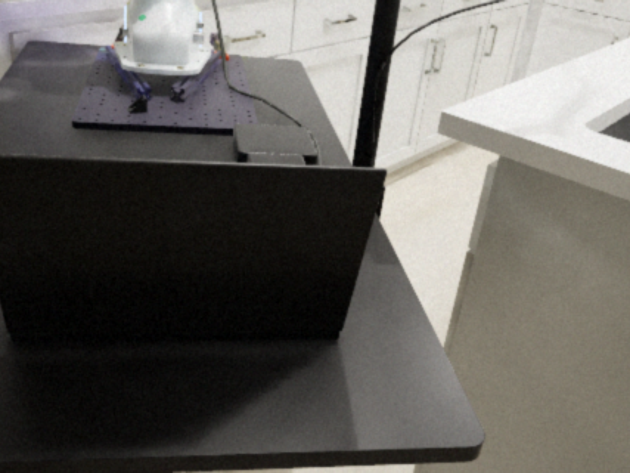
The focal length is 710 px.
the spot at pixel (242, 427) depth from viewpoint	61.0 cm
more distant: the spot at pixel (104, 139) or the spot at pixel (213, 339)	the spot at pixel (104, 139)
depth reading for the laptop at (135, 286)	63.0 cm
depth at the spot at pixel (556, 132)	108.8 cm
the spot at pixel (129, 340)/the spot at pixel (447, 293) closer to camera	the spot at pixel (129, 340)
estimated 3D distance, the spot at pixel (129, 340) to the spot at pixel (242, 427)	15.6 cm
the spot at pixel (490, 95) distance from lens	122.4 cm
